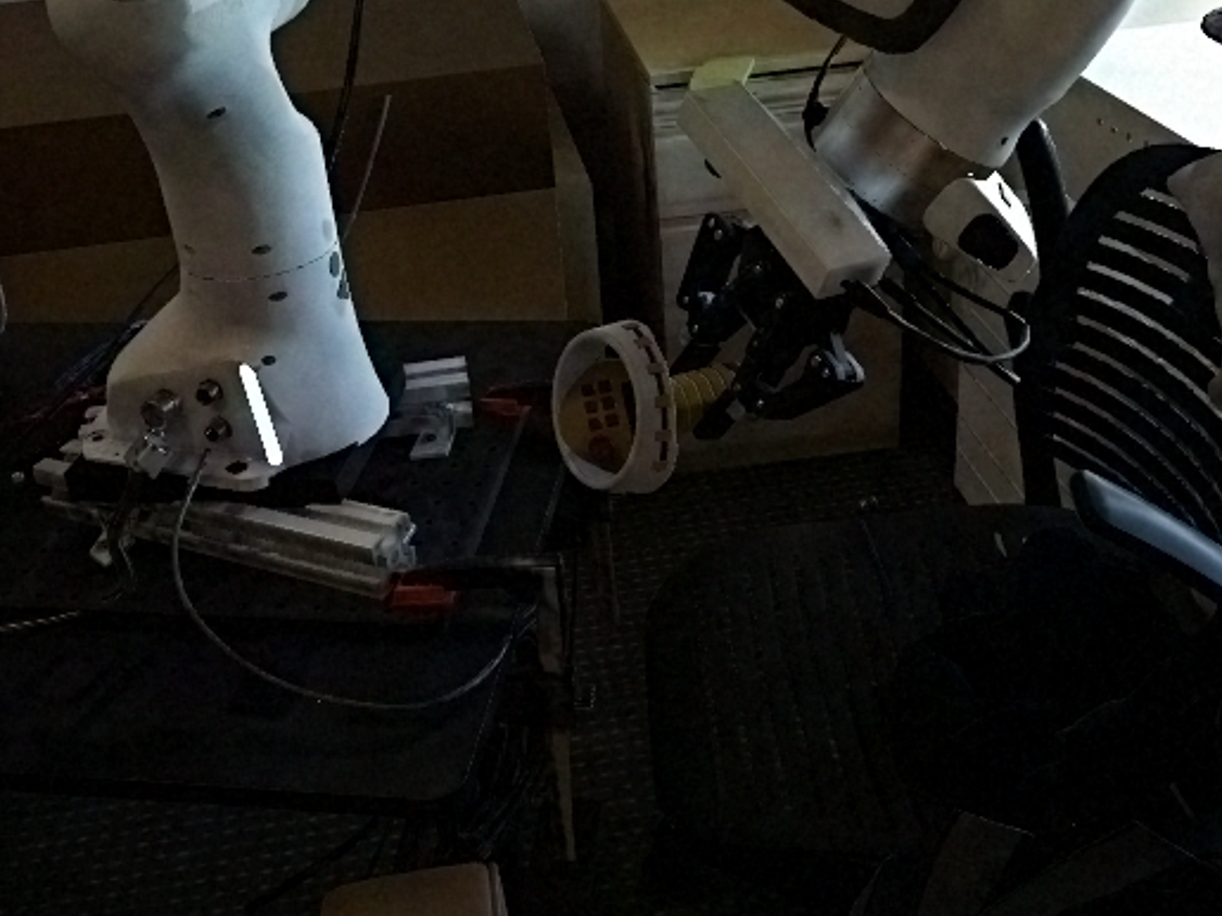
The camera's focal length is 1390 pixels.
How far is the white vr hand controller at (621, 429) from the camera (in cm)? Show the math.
Physical span ≈ 8.6 cm
Edge pixels: (597, 488), (657, 345)
Span in the image = sqrt((657 - 597)^2 + (488 - 345)^2) = 155 px
Depth = focal length * physical span / span in the image = 1390 * 8.6 / 155 = 77.1 cm
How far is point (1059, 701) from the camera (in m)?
1.118
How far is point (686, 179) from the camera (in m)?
2.052
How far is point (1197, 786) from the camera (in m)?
1.076
